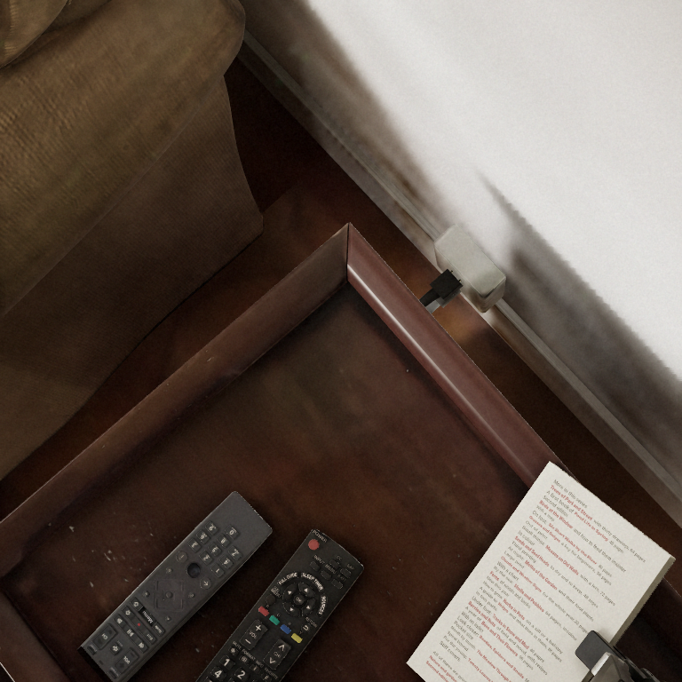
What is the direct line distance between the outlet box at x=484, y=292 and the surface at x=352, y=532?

39.0 cm

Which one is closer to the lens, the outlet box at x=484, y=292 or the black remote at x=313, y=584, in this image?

the black remote

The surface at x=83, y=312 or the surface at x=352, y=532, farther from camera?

the surface at x=83, y=312

